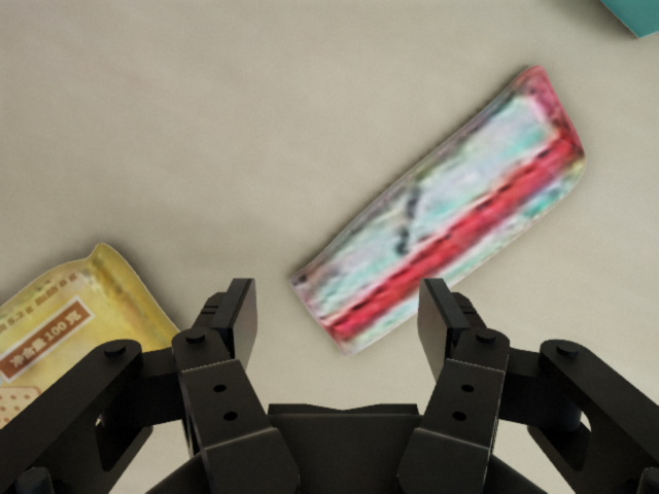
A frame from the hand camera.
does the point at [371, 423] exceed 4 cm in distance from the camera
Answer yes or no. Yes.
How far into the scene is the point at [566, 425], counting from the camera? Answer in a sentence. The range from the camera to the point at [566, 425] is 11.7 cm.
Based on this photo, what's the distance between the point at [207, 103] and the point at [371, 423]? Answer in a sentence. As the crow flies, the point at [207, 103] to the point at [371, 423] is 17.4 cm.
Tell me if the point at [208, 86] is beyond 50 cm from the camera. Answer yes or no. No.
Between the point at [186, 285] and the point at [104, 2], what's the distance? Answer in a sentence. The estimated distance from the point at [104, 2] to the point at [186, 285] is 13.4 cm.
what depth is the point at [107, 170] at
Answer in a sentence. From the look of it, the point at [107, 170] is 23.1 cm from the camera.
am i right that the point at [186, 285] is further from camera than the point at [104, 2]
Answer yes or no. Yes.
